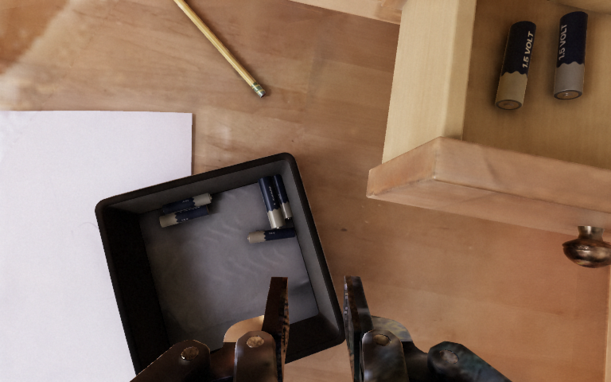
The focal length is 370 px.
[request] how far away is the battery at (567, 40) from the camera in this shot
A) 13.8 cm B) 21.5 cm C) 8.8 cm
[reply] B
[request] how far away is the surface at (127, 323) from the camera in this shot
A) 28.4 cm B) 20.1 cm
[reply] A
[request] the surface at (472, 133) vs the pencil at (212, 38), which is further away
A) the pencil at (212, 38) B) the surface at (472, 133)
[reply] A
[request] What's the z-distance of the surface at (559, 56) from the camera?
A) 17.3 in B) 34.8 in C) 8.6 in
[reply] C
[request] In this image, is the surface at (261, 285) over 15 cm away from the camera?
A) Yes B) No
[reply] A
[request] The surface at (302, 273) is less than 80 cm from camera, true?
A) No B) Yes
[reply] B
